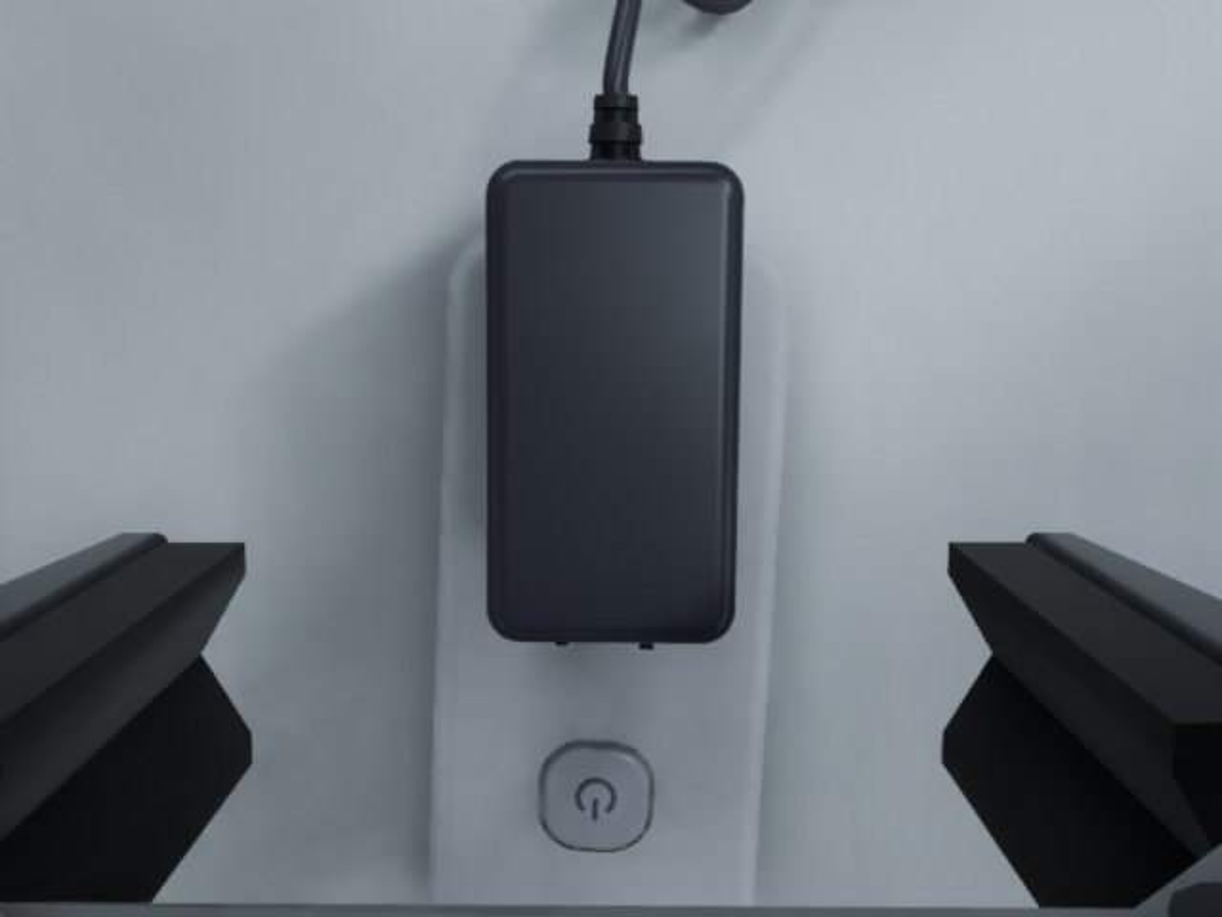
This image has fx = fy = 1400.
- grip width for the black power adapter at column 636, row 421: 1.1 inches
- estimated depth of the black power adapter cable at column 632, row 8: 7.5 inches
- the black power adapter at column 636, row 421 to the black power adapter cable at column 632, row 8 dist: 2.6 inches
